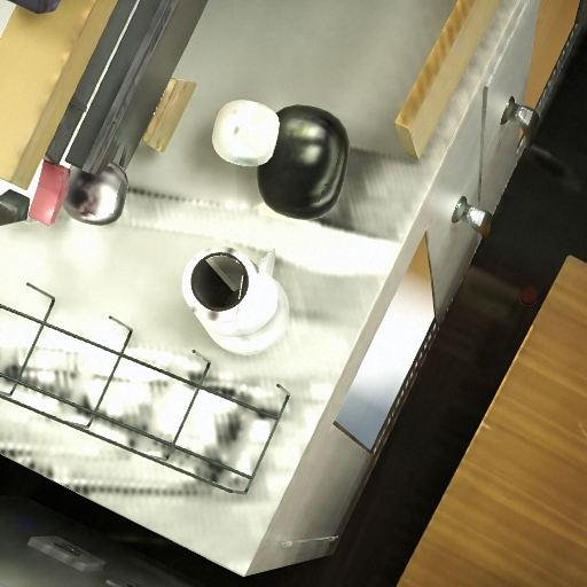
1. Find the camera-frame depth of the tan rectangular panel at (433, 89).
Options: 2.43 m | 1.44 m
1.44 m
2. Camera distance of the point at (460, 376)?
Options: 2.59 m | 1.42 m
2.59 m
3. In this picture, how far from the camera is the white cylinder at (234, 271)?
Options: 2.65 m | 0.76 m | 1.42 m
1.42 m
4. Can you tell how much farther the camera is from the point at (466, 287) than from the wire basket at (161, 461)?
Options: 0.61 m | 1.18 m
1.18 m
